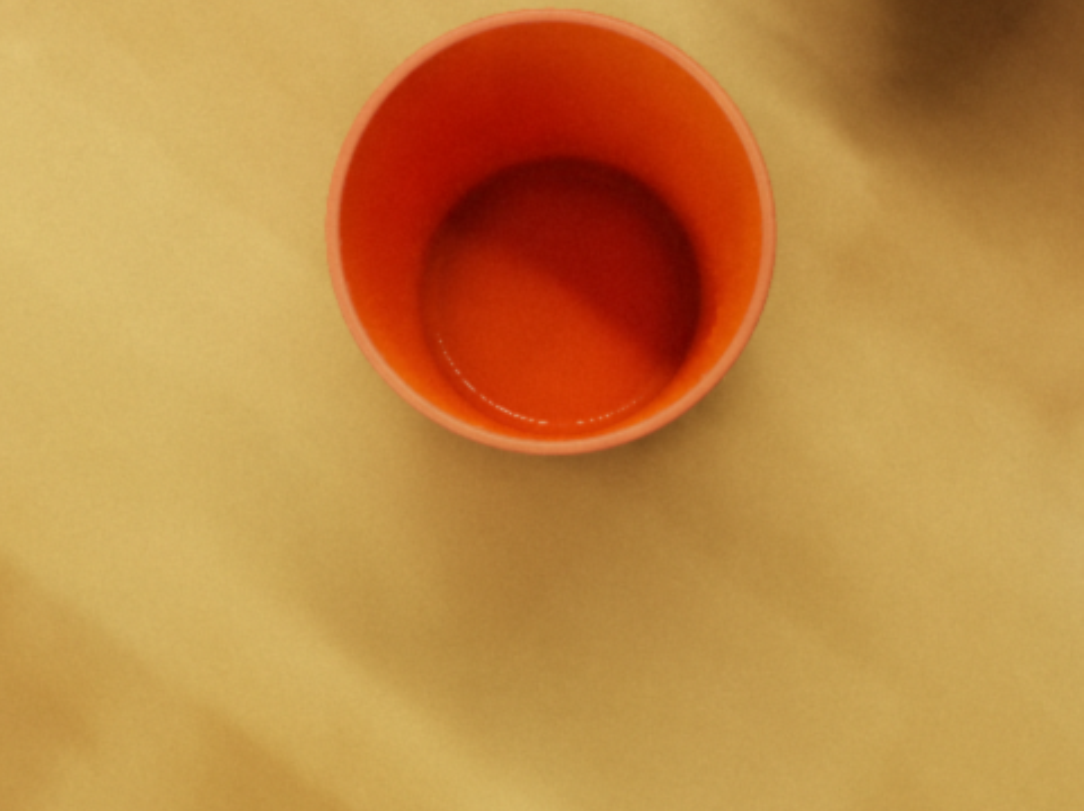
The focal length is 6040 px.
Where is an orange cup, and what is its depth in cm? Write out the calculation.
Position in the image: (530, 228)
Opposite edges: (392, 72), (709, 389)
Apparent size = √((709 − 392)² + (389 − 72)²) = 448 px
Real size ≈ 7.7 cm
Depth = focal length × real size / apparent size = 6040 × 7.7 / 448 = 103.8 cm
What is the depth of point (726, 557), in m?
1.108
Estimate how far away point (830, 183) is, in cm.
111.8
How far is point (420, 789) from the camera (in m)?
1.105
